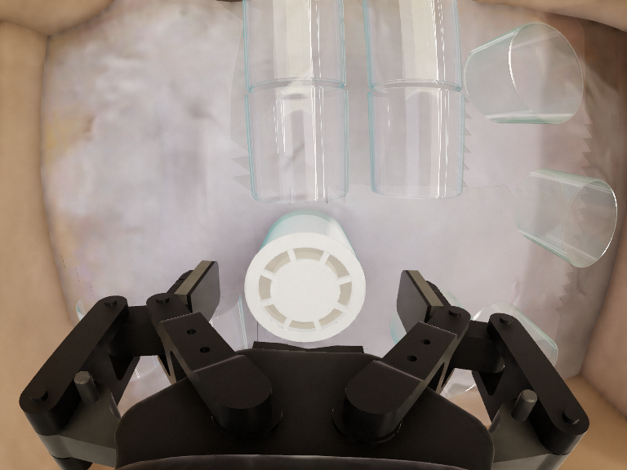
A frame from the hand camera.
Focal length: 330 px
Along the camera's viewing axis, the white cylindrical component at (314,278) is 0.148 metres out.
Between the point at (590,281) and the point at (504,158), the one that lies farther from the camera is the point at (590,281).
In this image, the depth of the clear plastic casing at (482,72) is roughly 0.148 metres.
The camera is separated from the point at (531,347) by 0.081 metres.
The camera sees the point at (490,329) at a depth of 0.097 metres.
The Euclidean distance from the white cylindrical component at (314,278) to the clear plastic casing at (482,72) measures 0.144 metres.
